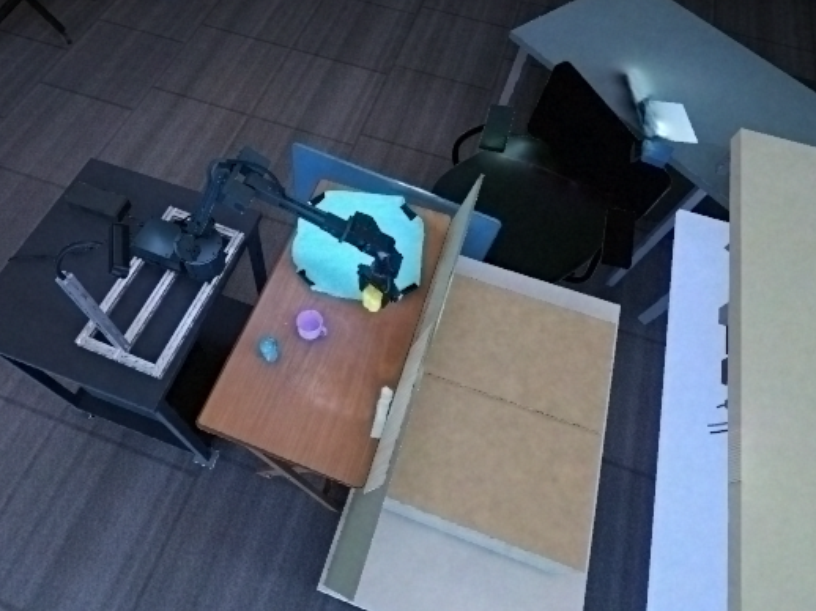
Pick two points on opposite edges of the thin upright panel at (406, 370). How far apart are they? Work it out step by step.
Real span ~ 80.6 cm
Endpoints: (338, 593), (454, 217)
Span in pixels = sqrt((454 - 338)**2 + (593 - 217)**2) = 393 px
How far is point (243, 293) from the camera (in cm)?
190.5
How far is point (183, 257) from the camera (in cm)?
104.0
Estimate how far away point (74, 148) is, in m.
2.203
